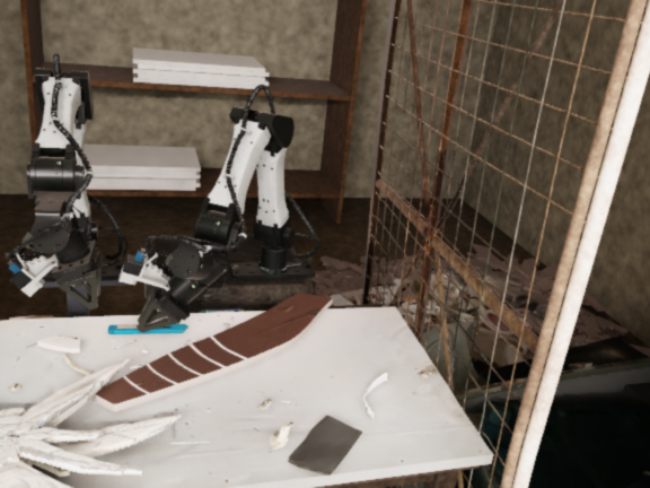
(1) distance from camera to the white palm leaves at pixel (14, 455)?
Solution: 33.7 in
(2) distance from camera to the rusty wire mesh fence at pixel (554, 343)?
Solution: 33.7 in
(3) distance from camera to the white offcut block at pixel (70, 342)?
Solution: 45.9 in
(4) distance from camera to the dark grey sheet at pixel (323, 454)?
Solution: 38.4 in
